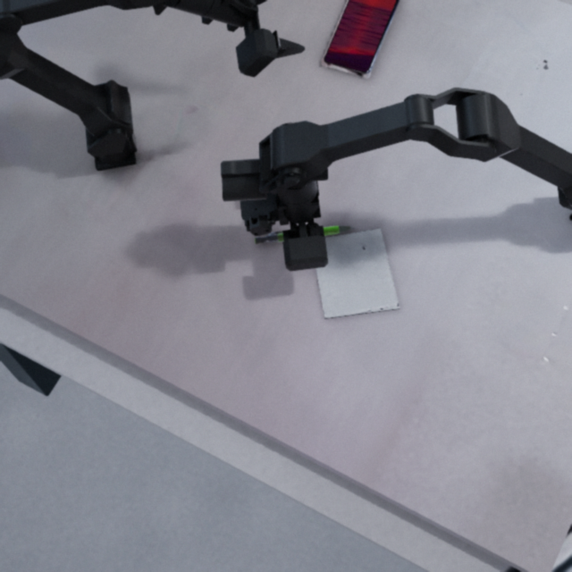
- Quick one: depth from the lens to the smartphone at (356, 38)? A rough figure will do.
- Around 208 cm
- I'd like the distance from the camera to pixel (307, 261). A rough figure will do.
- Around 183 cm
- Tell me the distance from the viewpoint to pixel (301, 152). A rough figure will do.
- Around 169 cm
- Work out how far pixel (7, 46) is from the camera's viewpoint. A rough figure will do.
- Around 170 cm
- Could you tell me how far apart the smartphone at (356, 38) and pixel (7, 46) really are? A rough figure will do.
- Around 62 cm
